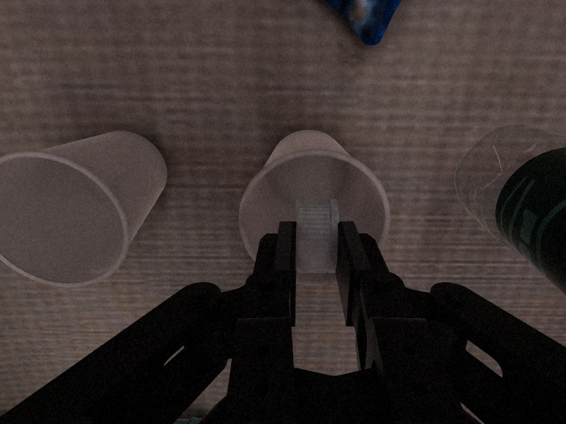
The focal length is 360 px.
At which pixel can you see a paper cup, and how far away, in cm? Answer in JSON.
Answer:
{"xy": [78, 205], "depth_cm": 22.0}

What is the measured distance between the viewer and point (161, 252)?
0.27 m

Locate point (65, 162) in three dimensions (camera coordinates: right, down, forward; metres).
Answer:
(-0.089, -0.021, 0.150)

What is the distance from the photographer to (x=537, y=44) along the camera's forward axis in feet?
0.65

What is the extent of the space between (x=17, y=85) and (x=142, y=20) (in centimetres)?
8.8

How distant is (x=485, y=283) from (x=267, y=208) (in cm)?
18.5

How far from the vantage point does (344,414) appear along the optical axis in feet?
0.22

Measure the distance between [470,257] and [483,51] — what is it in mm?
142

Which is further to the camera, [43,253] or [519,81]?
[519,81]

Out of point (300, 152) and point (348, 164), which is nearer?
point (300, 152)

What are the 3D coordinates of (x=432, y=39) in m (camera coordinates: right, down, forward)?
(0.086, -0.099, 0.199)

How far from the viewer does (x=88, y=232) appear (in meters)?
0.21

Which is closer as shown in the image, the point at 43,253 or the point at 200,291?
the point at 200,291

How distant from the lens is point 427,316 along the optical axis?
9.4 centimetres

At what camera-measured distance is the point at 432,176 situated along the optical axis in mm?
234

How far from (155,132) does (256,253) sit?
11.4cm

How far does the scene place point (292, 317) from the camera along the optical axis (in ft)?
0.38

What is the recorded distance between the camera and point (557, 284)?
144 millimetres
